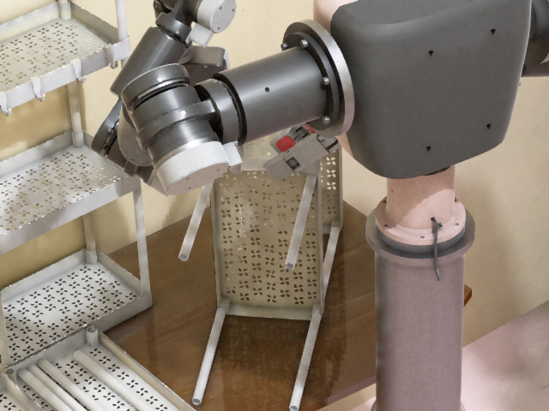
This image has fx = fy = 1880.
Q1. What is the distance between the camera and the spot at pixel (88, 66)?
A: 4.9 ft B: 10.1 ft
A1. B

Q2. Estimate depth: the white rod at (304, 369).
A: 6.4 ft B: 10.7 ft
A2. B

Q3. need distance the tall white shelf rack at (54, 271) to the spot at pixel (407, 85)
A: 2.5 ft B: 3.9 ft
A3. B

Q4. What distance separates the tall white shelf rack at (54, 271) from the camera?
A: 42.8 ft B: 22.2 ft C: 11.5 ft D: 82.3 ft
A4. C

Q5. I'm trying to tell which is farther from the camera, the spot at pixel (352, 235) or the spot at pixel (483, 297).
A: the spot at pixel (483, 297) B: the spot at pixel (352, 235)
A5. A

